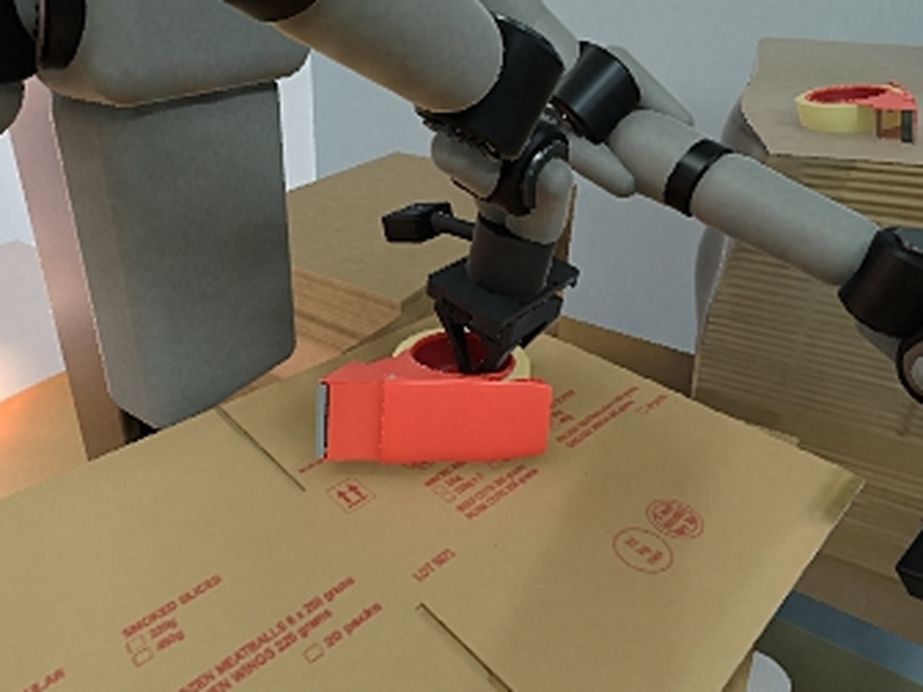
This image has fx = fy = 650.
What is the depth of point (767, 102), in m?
1.041
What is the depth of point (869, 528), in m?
0.968
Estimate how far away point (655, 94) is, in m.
0.569
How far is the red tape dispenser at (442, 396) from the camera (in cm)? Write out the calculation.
Real span ≈ 15.5 cm
Endpoints: (315, 396), (551, 396)
Apparent span = 551 - 315 = 236 px
Depth = focal length · real span / apparent span = 650 · 15.5 / 236 = 42.7 cm
